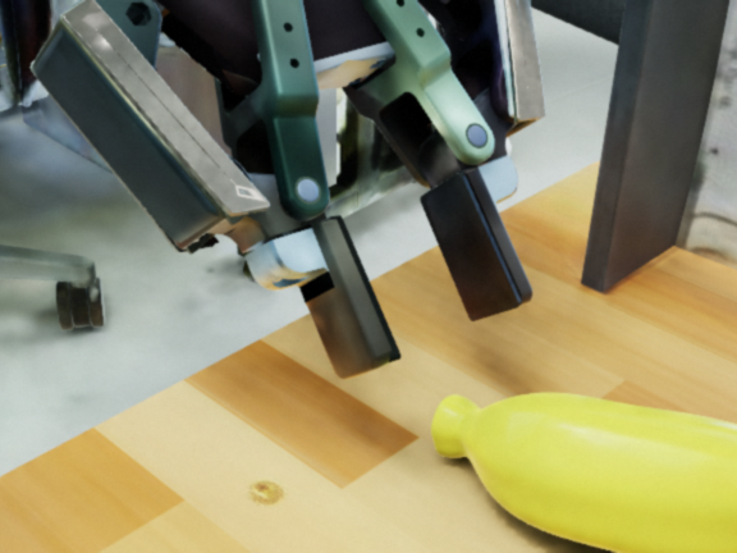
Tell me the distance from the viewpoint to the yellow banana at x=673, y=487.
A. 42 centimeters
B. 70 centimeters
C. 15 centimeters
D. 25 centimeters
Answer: D
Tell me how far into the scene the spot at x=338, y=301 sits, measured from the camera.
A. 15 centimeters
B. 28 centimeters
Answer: B
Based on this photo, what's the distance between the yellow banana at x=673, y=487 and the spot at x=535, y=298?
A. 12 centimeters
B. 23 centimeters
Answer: A
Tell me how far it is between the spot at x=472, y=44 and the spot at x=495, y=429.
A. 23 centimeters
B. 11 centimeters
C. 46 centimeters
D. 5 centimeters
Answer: B
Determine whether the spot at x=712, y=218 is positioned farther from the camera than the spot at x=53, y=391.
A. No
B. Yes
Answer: A
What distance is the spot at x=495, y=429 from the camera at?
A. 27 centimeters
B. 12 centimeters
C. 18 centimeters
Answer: A
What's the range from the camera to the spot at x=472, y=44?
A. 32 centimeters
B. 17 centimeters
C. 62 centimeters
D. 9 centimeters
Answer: A
